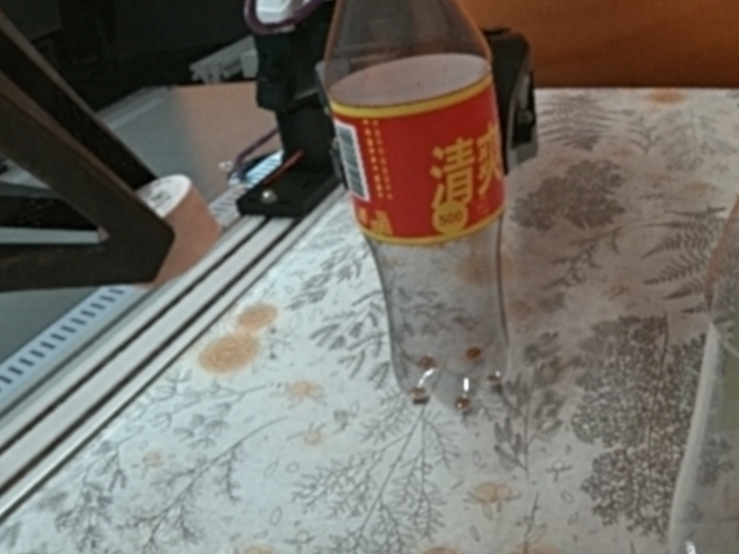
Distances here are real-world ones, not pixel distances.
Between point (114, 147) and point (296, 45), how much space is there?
1.279ft

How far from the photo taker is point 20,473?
34.1 centimetres

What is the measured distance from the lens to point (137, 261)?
14.6 cm

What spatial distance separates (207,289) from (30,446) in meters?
0.180

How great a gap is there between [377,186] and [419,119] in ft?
0.116

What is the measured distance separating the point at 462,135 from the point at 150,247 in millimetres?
150

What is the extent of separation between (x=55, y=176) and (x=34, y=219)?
1.84 inches

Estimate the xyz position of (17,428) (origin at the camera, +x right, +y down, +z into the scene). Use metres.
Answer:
(-0.213, 0.101, 0.368)

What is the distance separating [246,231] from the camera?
21.94 inches

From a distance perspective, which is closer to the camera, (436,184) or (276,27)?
(436,184)

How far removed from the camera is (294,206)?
1.818 feet

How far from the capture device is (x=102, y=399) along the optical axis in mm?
395

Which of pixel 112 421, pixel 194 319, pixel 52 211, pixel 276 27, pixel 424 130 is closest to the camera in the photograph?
pixel 52 211

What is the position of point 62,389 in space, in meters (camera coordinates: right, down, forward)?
(-0.195, 0.078, 0.399)

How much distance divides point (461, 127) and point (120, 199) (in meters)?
0.156

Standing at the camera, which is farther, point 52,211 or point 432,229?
point 432,229

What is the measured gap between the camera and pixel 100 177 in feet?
0.433

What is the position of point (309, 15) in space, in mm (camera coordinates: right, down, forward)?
(-42, -196, 475)

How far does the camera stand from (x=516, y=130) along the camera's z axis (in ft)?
1.113

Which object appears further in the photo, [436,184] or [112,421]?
[112,421]

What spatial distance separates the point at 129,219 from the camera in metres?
0.140

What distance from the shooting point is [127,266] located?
146mm

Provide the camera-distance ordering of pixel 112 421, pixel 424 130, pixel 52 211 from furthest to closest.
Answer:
pixel 112 421 → pixel 424 130 → pixel 52 211
